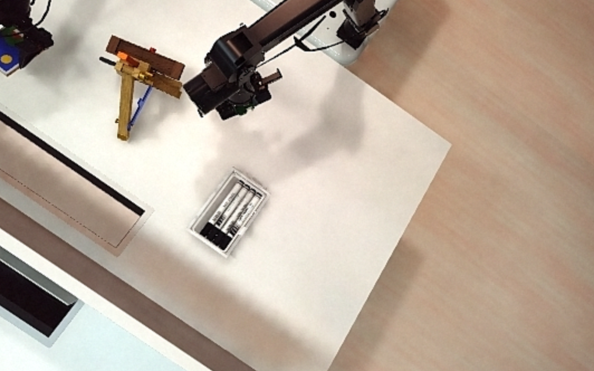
[request] Which lies at the greater depth: the beige rectangular panel at pixel <49, 179> or the point at <400, 135>?
A: the beige rectangular panel at pixel <49, 179>
B: the point at <400, 135>
[reply] B: the point at <400, 135>
[request] Estimate how far from the lens the point at <106, 367> is.
A: 1.473 m
B: 0.886 m
[reply] B: 0.886 m
[request] For this image, determine the depth of the point at <137, 248>.
A: 0.304 m
B: 0.533 m
C: 1.635 m
D: 0.933 m
[reply] D: 0.933 m
[request] How far from the wooden leg at pixel <121, 134> is the beige rectangular panel at pixel <49, 179>?
A: 0.318 m
B: 0.164 m
[reply] B: 0.164 m
